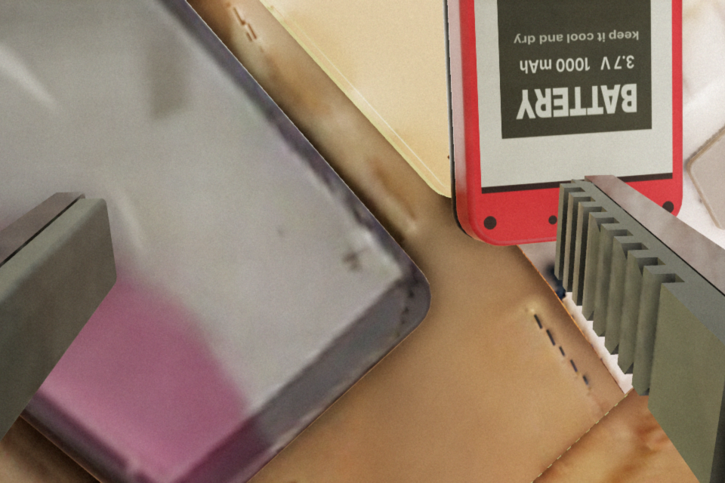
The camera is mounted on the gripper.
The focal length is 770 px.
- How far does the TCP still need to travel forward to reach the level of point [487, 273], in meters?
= 0.069
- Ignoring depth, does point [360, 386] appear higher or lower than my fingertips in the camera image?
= Lower.
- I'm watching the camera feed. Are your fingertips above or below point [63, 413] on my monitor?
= Above.
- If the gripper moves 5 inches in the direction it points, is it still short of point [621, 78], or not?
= No.
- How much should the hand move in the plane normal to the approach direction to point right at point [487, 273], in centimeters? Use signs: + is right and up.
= [+3.4, -3.3]
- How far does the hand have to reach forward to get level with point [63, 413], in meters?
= 0.035
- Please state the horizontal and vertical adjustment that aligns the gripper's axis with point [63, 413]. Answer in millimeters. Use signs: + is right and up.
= [-53, -48]
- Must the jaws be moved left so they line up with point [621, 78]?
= No.
